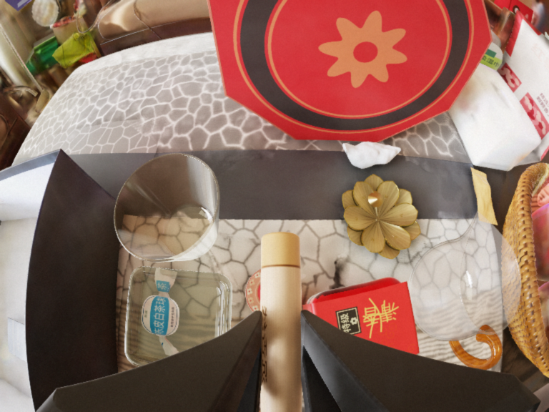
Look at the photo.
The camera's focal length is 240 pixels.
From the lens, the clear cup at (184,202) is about 9.4 inches away.
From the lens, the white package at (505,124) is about 7.7 inches away.
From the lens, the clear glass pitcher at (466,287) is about 7.8 inches away.
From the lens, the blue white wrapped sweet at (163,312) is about 7.0 inches away.
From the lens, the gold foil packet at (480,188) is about 9.6 inches away.
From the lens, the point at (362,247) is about 9.1 inches away.
